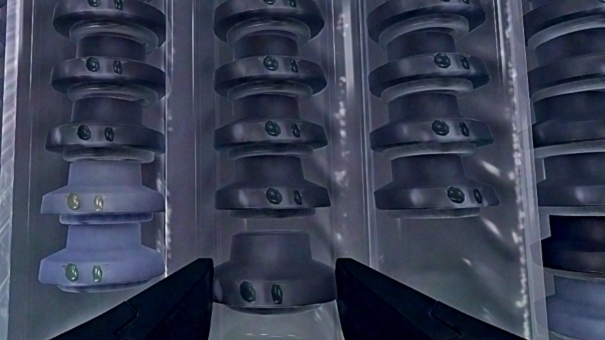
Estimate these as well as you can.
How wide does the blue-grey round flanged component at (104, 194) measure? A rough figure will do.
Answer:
2 cm
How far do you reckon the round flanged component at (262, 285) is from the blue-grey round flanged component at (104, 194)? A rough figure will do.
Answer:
6 cm
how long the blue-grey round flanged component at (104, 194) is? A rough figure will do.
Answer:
3 cm
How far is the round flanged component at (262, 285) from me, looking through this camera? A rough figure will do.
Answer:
11 cm
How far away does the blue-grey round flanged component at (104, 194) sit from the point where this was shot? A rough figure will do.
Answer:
13 cm
